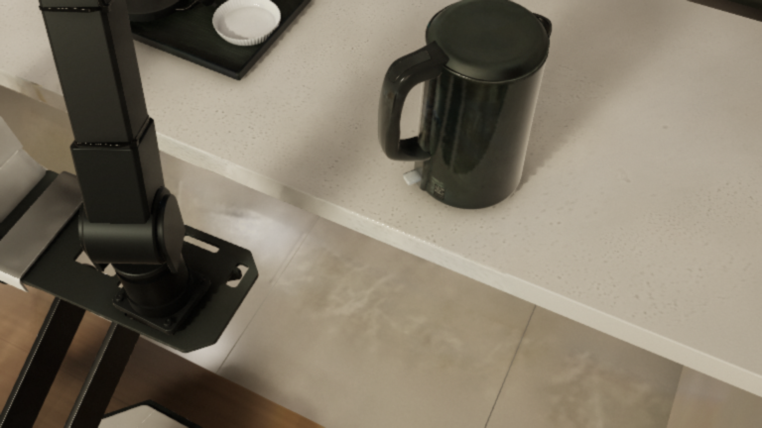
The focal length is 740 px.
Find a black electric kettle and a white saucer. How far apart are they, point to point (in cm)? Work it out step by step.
Black electric kettle: at (465, 152), depth ≈ 84.7 cm
White saucer: at (231, 18), depth ≈ 113.2 cm
Gap in the image plane ≈ 39.8 cm
Depth gap = 113.2 - 84.7 = 28.5 cm
Distance = √(gap in the image plane² + depth gap²) = √(39.8² + 28.5²) = 49.0 cm
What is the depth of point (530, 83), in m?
0.780
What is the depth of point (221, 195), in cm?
201.5
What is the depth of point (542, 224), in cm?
92.1
